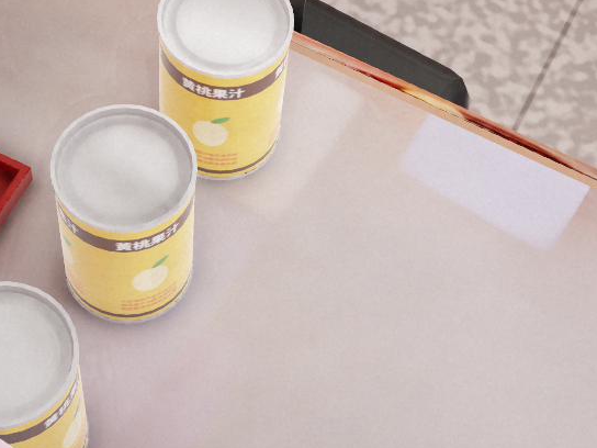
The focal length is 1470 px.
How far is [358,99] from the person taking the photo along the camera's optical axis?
75.7 cm

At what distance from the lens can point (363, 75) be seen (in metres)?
0.764

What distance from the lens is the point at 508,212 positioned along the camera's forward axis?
732mm

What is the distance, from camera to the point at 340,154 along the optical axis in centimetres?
74.0

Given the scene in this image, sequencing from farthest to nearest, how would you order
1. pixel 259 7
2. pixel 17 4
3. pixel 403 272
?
pixel 17 4 > pixel 403 272 > pixel 259 7

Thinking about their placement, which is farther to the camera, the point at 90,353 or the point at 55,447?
the point at 90,353

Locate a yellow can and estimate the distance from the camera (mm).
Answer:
(236, 33), 660 mm

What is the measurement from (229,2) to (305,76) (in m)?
0.102

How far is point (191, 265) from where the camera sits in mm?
693

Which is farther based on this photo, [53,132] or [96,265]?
[53,132]

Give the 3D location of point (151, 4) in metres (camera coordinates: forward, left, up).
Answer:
(0.775, 0.077, 0.116)

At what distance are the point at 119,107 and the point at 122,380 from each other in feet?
0.421

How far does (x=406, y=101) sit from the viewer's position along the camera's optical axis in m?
0.758

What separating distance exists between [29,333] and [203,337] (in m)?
0.121

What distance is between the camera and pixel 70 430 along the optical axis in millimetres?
612

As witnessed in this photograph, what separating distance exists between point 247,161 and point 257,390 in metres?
0.115

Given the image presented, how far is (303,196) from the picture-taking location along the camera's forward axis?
2.386ft

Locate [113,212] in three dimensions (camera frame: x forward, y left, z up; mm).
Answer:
(612, 77, 5)
